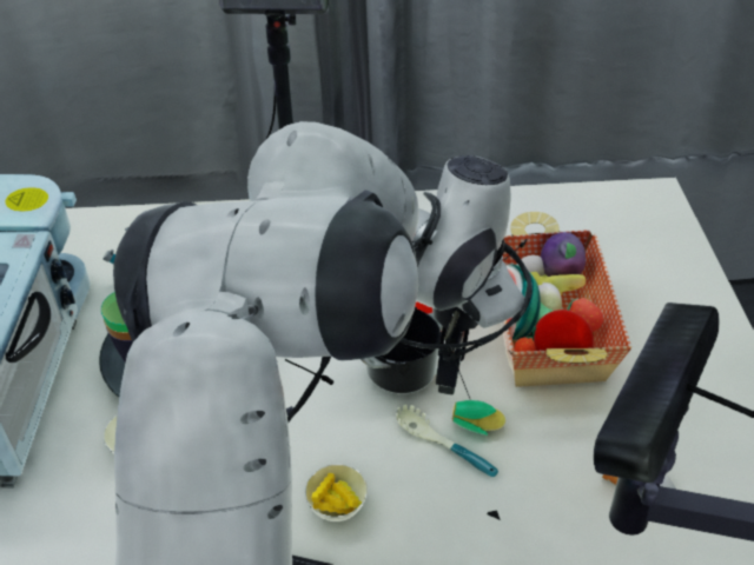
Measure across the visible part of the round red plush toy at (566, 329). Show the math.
Physical size ≈ 8.2 cm
Edge pixels: (532, 331), (589, 328)
Apparent size = √((589 - 532)² + (331 - 328)²) = 57 px
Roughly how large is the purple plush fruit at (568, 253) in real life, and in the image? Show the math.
Physical size ≈ 7.0 cm
Edge pixels: (540, 255), (585, 252)
Apparent size = √((585 - 540)² + (255 - 252)²) = 45 px
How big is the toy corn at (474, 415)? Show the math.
Physical size ≈ 7.8 cm
Edge pixels: (452, 408), (504, 425)
Apparent size = √((504 - 452)² + (425 - 408)²) = 55 px
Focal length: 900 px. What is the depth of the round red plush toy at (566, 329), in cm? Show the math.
Depth = focal length × physical size / apparent size = 900 × 8.2 / 57 = 129.5 cm
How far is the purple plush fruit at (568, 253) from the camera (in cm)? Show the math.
Depth = focal length × physical size / apparent size = 900 × 7.0 / 45 = 140.0 cm
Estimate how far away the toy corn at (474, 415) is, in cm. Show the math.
Depth = focal length × physical size / apparent size = 900 × 7.8 / 55 = 127.6 cm
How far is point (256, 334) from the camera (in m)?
0.552
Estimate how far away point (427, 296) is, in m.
0.967
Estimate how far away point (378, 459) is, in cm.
126.8
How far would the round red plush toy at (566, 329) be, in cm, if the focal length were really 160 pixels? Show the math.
Depth = focal length × physical size / apparent size = 160 × 8.2 / 57 = 23.0 cm
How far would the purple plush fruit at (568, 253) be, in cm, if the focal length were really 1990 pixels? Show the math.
Depth = focal length × physical size / apparent size = 1990 × 7.0 / 45 = 309.6 cm
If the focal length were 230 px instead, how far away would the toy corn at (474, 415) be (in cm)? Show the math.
Depth = focal length × physical size / apparent size = 230 × 7.8 / 55 = 32.6 cm
